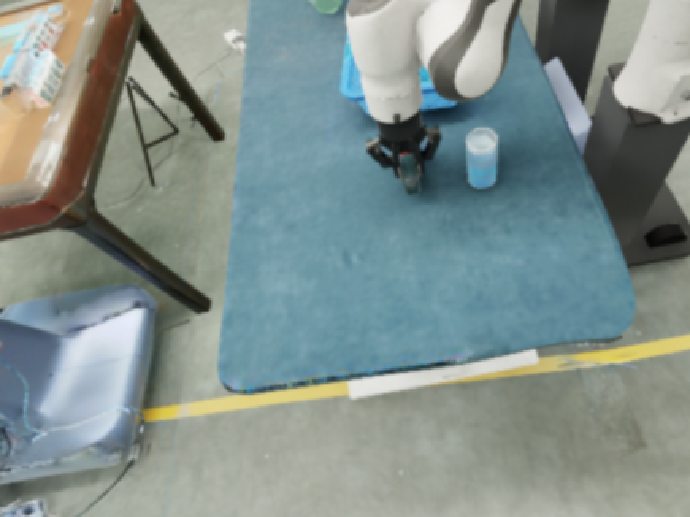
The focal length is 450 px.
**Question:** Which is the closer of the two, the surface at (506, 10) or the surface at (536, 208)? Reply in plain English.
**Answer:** Comparing how far the surface at (506, 10) and the surface at (536, 208) are from the camera, the nearer is the surface at (506, 10).

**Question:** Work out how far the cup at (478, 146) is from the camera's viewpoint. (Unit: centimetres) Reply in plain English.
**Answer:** The z-distance from the camera to the cup at (478, 146) is 80.2 cm.

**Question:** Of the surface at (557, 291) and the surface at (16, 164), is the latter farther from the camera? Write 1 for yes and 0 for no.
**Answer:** 1

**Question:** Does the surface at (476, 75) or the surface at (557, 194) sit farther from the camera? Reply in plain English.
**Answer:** Ranking the surface at (476, 75) and the surface at (557, 194) by depth, the farther comes out as the surface at (557, 194).

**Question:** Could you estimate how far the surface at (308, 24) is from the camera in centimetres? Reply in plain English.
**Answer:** The surface at (308, 24) sits 123.7 cm from the camera.

